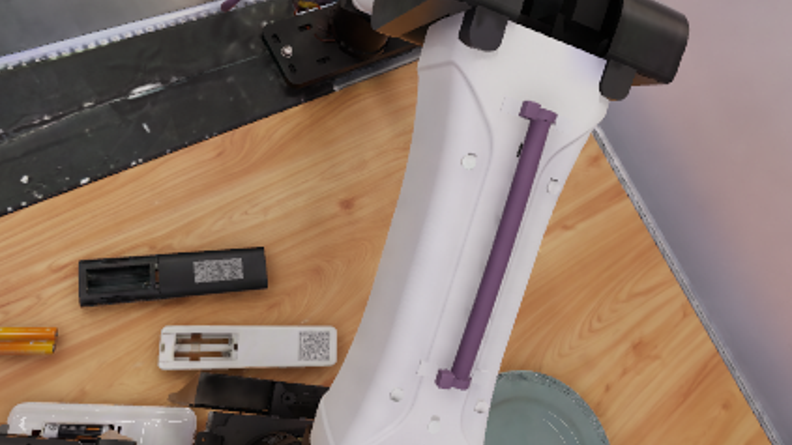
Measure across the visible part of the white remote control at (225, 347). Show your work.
True size ~ 14.9 cm
Opposite edges: (159, 347), (336, 347)
Size in the image = 336 - 159 = 177 px
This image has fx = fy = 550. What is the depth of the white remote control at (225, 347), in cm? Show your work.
Distance from the camera = focal length * true size / size in the image = 550 * 14.9 / 177 = 46.3 cm
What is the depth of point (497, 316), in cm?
19.9
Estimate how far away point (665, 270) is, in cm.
70.6
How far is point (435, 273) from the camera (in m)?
0.189
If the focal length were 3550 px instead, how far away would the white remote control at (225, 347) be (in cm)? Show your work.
Distance from the camera = focal length * true size / size in the image = 3550 * 14.9 / 177 = 298.8 cm
